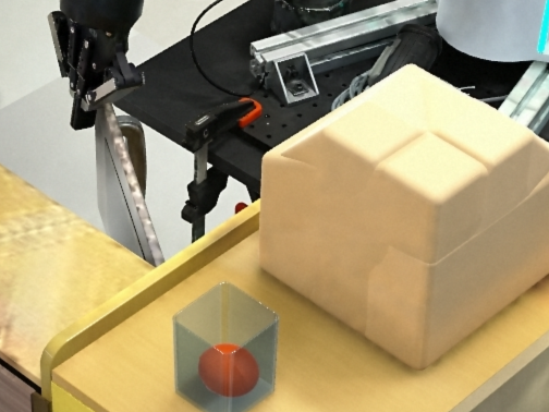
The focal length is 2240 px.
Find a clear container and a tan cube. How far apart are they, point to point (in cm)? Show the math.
Clear container: pixel (227, 314), depth ≈ 170.8 cm
Tan cube: pixel (447, 232), depth ≈ 165.4 cm
Offset across the image ≈ 17.8 cm
Depth offset = 170.8 − 165.4 = 5.4 cm
Straight-line distance = √(offset across the image² + depth offset²) = √(17.8² + 5.4²) = 18.6 cm
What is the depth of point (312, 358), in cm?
174.1
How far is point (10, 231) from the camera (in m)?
1.87
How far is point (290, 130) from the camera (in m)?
2.43
